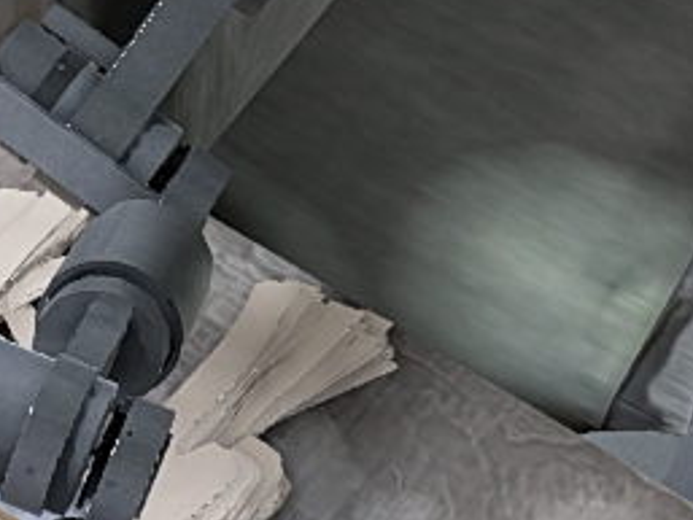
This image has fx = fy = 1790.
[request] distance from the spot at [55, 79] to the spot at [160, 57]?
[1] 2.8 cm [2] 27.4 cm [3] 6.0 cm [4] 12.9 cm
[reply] 3
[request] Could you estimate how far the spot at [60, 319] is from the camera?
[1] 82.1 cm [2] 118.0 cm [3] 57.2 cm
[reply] 1
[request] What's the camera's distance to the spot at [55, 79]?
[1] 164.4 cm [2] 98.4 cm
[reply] 2
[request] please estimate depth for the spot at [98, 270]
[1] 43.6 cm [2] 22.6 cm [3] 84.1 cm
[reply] 3
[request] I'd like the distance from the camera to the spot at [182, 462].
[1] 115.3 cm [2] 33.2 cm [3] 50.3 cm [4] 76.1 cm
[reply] 1
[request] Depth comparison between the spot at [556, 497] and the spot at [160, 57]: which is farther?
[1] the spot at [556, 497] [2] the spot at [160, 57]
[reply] 1
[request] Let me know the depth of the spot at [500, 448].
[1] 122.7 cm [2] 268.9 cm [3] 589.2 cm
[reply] 1
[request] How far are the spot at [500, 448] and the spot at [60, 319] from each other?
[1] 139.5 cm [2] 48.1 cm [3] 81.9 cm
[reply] 2
